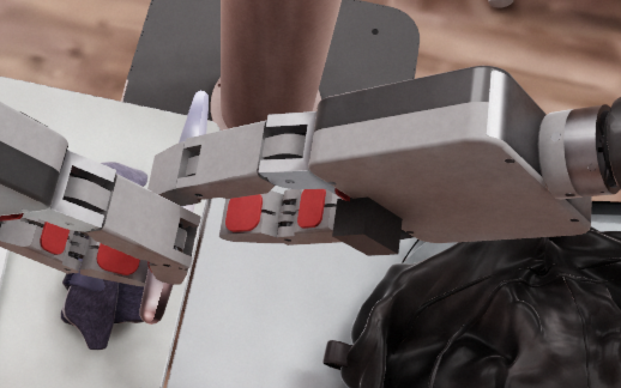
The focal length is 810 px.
Query: Depth of the long slim metallic rod near (155, 297) from the viewer?
Result: 22.6 inches.
Query: Find the distance between pixel (289, 340) and the camera.
Result: 30.5 inches.
Query: Along the viewing direction, how far away is pixel (367, 25)?
Result: 57.7 inches.
Query: Please report the distance between the lens and pixel (391, 58).
Result: 57.1 inches.
Query: does pixel (499, 126) sit further than 7 inches away from the lens
Result: Yes.
